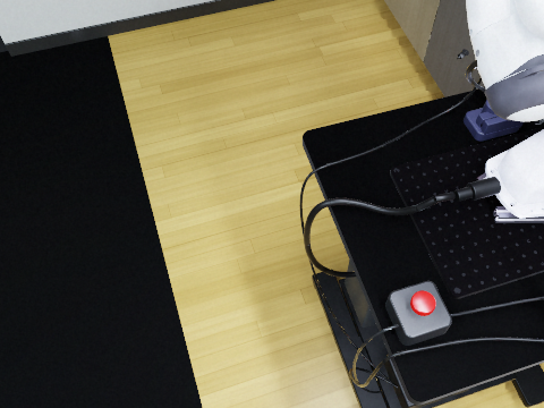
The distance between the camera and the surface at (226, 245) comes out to 79 inches.
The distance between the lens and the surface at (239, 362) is 71 inches.
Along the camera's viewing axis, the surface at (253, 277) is 77 inches out.
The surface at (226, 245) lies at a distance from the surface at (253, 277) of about 6 inches.
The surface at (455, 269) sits 43 inches from the camera.
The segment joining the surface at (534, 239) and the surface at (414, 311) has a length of 12 inches.
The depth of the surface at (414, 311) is 39 inches.
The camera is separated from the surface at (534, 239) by 44 inches.
